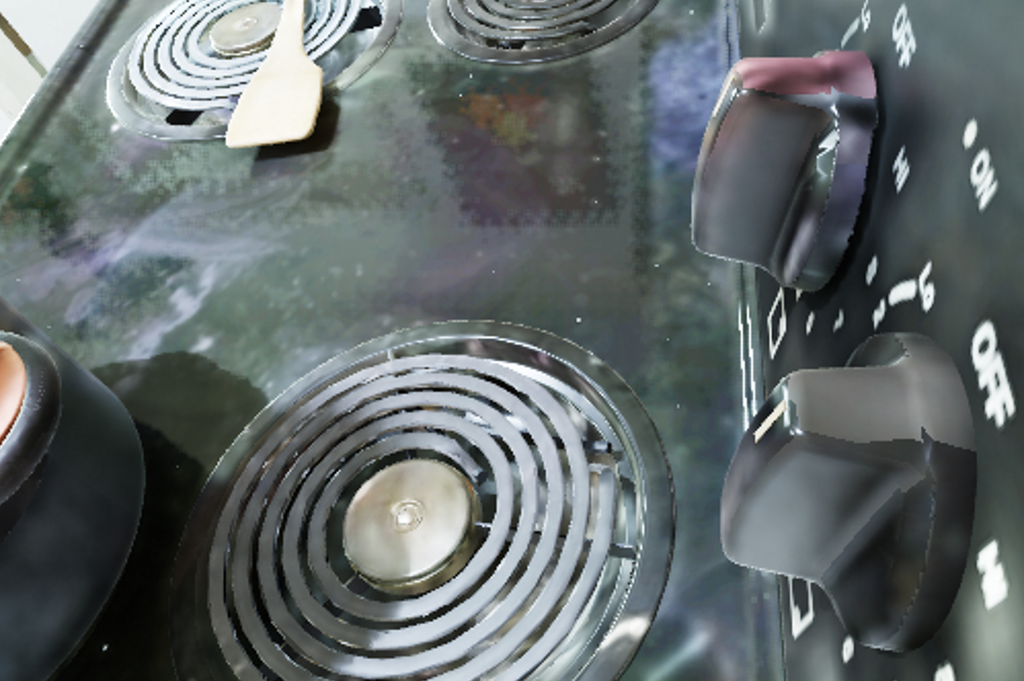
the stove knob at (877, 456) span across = 1.3 inches
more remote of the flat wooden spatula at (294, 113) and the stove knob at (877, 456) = The flat wooden spatula
